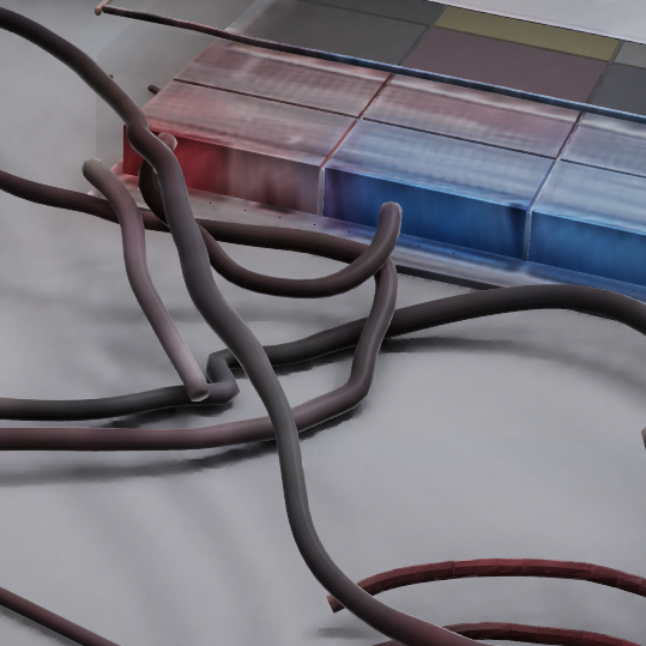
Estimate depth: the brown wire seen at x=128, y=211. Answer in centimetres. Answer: 70.9
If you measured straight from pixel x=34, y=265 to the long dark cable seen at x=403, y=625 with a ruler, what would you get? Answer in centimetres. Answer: 18.4
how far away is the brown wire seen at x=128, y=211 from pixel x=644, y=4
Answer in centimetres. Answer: 14.6
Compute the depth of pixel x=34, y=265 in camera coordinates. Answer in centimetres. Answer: 73.8
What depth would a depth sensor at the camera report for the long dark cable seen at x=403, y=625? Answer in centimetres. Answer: 58.7
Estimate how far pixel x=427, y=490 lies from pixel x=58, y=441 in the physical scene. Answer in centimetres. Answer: 7.6
